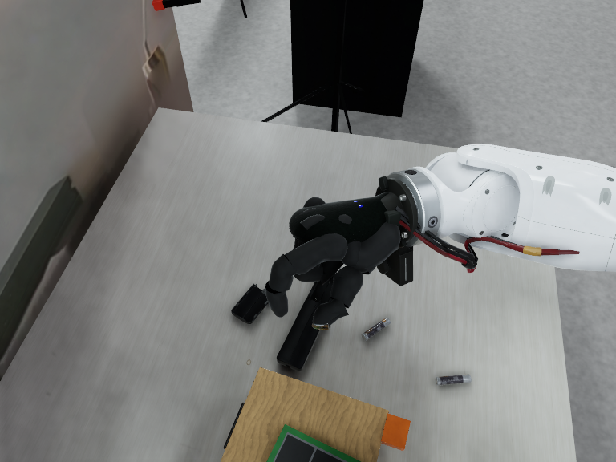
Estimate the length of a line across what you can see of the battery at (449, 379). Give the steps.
True size ~ 4.5 cm
Edges: (435, 381), (471, 378)
Apparent size = sqrt((471 - 435)**2 + (381 - 378)**2) = 36 px
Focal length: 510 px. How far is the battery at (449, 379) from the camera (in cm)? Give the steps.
Distance = focal length * true size / apparent size = 510 * 4.5 / 36 = 63.8 cm
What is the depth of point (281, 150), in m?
0.89
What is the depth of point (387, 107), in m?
2.04
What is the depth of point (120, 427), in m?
0.61
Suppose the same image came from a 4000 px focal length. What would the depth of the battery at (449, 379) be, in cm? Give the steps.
Distance = focal length * true size / apparent size = 4000 * 4.5 / 36 = 500.0 cm
